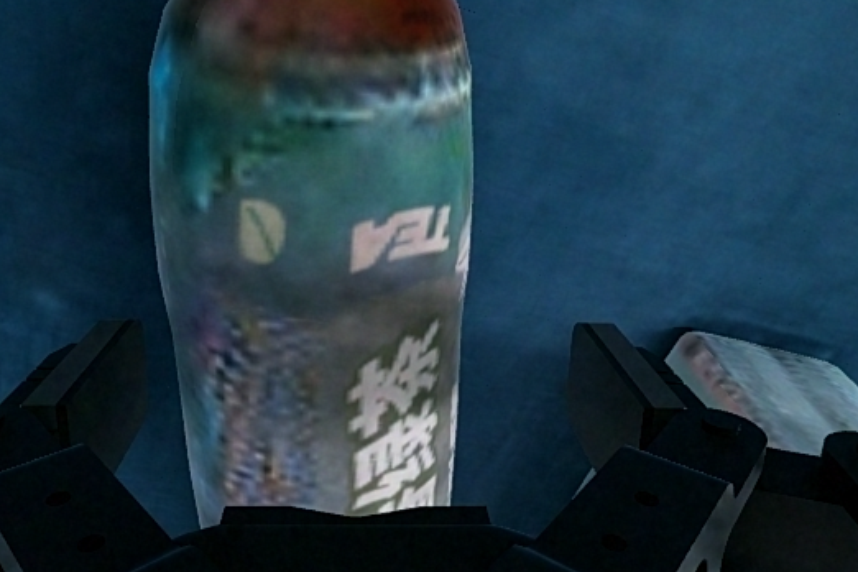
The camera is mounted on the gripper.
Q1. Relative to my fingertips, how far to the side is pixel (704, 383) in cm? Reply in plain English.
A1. The horizontal offset in the image from the tool tip to pixel (704, 383) is 8.5 centimeters right.

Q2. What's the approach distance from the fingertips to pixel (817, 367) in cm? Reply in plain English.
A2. The remaining forward travel before the fingers are even with pixel (817, 367) is 3.4 centimeters.

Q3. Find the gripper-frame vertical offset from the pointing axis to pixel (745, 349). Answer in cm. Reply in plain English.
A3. For the arm to point straight at pixel (745, 349), its up/down shift in the gripper's own frame is 1.5 centimeters down.

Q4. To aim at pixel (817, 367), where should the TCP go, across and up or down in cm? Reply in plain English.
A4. To center pixel (817, 367) on the tool axis, the gripper moves 12.2 centimeters right and 2.1 centimeters down.

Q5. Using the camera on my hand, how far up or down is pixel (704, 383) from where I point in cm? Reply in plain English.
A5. In the gripper frame, pixel (704, 383)'s up/down displacement from the approach line is 1.9 centimeters down.

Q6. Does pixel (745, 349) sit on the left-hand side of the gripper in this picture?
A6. No

